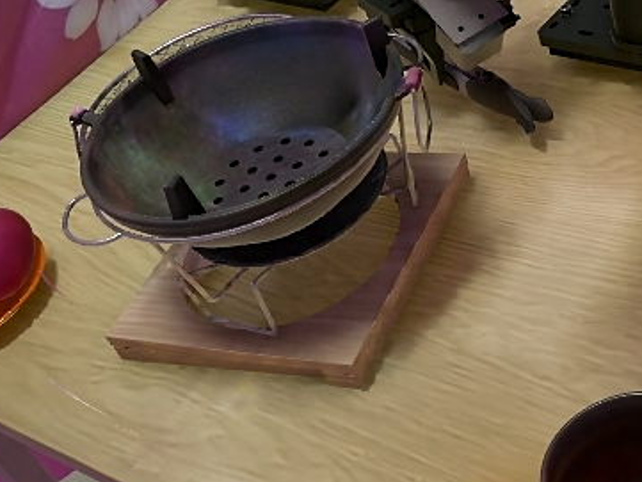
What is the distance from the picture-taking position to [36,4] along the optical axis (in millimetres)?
1222

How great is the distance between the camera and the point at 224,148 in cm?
89.1

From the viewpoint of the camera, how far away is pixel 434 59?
3.125 feet

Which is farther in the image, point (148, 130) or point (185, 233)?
point (148, 130)

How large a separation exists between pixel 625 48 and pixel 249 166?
1.034ft

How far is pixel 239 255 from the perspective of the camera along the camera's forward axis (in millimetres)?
832

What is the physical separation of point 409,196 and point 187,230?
21.1cm

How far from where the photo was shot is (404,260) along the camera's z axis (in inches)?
32.30

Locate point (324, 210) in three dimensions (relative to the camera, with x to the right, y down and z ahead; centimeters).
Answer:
(0.3, -2.0, 76.0)

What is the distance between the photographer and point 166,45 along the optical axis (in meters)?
1.230

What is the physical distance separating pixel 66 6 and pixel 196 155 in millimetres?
436

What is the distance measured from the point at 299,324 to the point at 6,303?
0.993 feet

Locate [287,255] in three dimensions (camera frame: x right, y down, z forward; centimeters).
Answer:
(-2.3, 1.0, 81.2)

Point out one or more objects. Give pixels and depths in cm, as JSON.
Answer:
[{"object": "wooden base board", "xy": [159, 319], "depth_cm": 86.8}, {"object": "round metal bowl", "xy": [304, 128], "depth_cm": 87.5}]

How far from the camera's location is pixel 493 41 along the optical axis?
0.877 metres

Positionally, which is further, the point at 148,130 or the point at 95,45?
the point at 95,45

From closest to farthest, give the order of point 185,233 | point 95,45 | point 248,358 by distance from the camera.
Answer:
point 185,233 → point 248,358 → point 95,45

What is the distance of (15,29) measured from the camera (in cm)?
121.0
